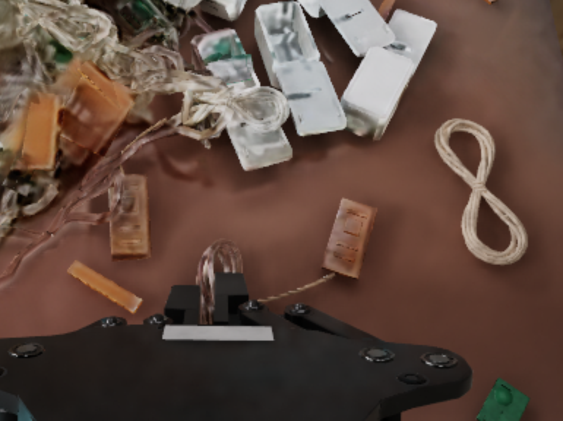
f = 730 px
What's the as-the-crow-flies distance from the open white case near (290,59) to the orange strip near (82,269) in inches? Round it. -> 4 inches
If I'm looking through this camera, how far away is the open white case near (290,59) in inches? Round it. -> 10 inches
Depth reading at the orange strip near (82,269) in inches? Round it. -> 8 inches
